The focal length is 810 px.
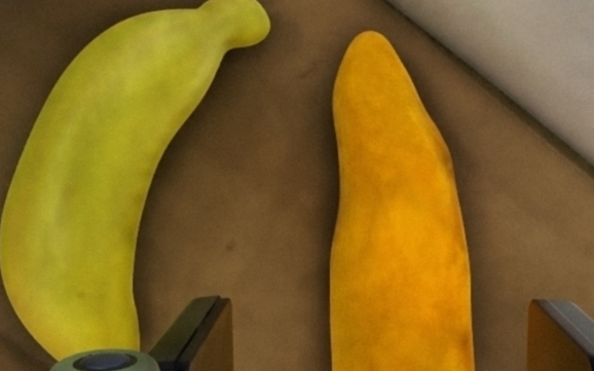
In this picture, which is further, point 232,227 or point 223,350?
point 232,227

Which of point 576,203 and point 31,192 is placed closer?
point 31,192

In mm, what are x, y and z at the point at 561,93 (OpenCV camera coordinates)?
(68, -24, 204)

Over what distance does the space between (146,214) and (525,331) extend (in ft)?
0.352

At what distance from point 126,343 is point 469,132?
10.8 cm

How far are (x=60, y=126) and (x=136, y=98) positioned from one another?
0.017 m

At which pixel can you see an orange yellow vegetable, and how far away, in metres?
(428,363), 0.180 metres

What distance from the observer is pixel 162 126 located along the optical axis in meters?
0.182

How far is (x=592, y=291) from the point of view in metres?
0.227

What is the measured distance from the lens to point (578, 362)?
0.335 feet

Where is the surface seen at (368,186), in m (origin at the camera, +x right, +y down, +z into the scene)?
(0.018, 0.000, 0.197)

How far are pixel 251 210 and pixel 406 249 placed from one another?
1.77 inches

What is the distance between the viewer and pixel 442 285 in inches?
7.33

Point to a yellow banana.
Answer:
[83, 222]

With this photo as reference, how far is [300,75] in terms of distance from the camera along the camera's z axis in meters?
0.221

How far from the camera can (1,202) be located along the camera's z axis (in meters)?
0.201

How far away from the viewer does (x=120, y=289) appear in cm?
18.0

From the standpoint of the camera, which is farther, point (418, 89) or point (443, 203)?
point (418, 89)

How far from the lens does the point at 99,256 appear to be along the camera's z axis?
175 millimetres
